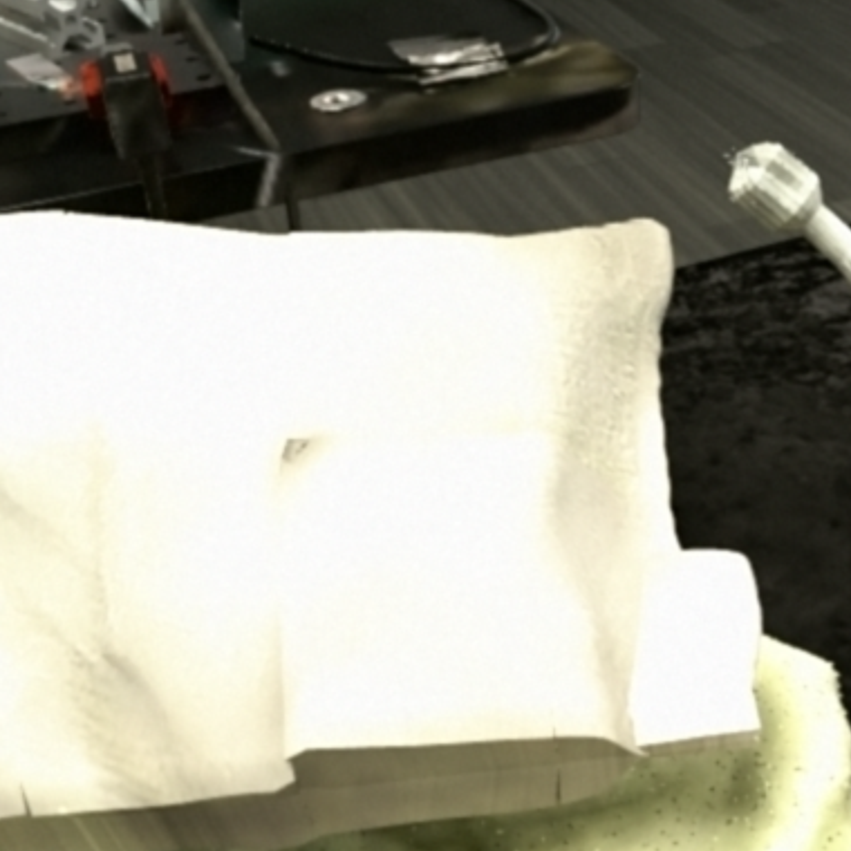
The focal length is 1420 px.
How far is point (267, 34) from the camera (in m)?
0.632
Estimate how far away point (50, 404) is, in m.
0.291
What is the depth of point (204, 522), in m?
0.280
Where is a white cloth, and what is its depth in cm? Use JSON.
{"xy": [61, 578], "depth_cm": 28.1}
